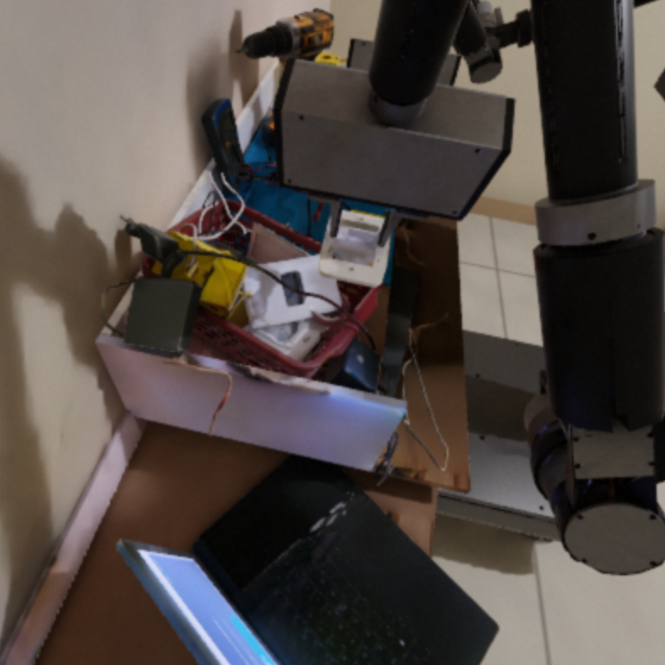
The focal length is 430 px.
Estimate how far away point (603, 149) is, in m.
0.182
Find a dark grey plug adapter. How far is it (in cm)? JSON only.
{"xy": [164, 252], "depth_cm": 46.8}
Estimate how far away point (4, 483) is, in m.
0.383
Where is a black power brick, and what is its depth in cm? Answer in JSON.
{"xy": [154, 320], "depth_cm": 45.7}
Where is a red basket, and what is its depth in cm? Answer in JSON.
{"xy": [334, 349], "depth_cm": 46.8}
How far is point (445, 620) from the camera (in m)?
0.529
